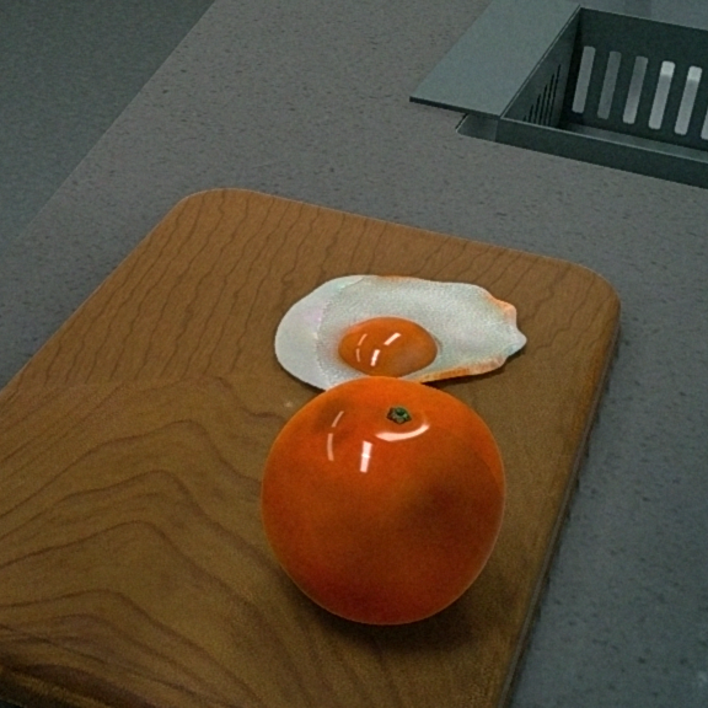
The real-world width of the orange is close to seven centimetres.
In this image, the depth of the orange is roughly thirty-seven centimetres.
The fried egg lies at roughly fifty-five centimetres from the camera.
